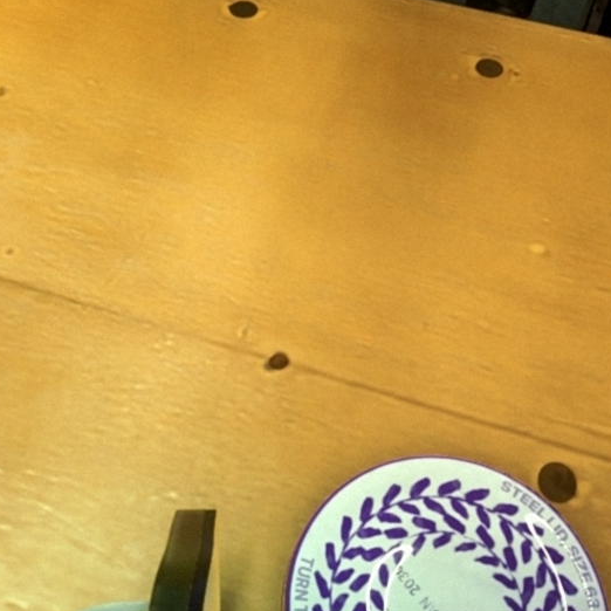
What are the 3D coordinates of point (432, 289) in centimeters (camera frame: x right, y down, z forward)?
(3.2, -0.4, 23.2)

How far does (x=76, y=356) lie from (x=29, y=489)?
0.034 m

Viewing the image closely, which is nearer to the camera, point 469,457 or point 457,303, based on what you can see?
point 469,457

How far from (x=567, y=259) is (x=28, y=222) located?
0.143 m

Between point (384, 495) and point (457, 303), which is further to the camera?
point (457, 303)

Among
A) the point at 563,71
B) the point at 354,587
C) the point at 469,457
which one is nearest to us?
the point at 354,587

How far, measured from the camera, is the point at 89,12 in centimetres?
28.4

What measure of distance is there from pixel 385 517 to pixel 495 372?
0.158ft

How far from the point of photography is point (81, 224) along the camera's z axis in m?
0.240

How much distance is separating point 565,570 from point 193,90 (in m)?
0.166

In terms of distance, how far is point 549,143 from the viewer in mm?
260

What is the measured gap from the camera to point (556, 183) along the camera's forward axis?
25.2 centimetres

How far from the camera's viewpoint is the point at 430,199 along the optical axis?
0.813ft

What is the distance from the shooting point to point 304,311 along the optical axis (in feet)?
0.747

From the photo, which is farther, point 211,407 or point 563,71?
point 563,71

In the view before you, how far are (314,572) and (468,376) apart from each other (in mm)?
62

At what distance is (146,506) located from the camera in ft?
0.657

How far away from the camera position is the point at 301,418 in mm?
212

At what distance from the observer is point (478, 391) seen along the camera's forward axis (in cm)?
21.8

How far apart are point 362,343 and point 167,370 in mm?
48

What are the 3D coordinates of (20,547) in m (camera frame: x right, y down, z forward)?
(-0.061, 0.052, 0.194)

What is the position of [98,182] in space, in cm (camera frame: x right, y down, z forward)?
(-5.7, -3.4, 24.7)

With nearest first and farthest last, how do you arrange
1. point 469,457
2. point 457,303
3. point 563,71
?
point 469,457 < point 457,303 < point 563,71
